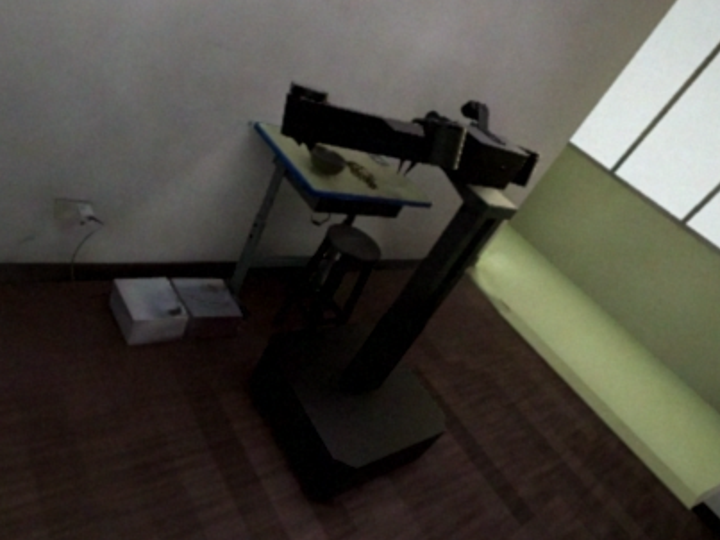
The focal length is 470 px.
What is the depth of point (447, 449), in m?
2.141
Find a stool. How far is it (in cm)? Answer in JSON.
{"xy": [356, 245], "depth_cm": 189.8}
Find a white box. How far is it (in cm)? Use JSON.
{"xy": [145, 310], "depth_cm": 175.8}
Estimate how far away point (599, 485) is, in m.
2.455
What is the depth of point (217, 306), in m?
1.943
